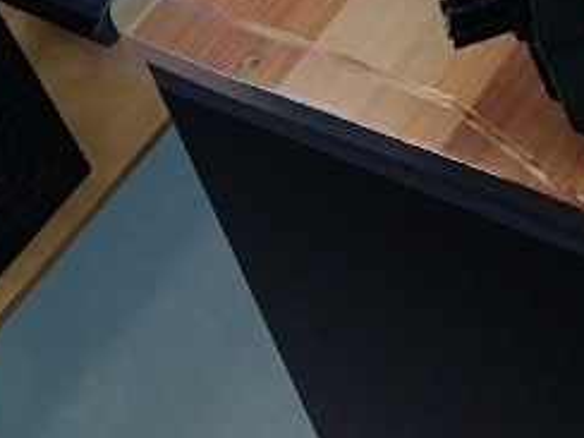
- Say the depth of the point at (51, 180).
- 79.2 cm
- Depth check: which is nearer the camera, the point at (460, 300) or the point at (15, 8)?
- the point at (460, 300)
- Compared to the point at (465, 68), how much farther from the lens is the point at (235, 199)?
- 10.7 cm
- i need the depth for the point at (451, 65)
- 33.8 cm
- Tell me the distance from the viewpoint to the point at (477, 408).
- 46.6 cm
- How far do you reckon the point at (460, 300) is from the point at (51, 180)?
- 46.9 cm
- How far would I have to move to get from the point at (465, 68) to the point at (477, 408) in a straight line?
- 18.4 cm
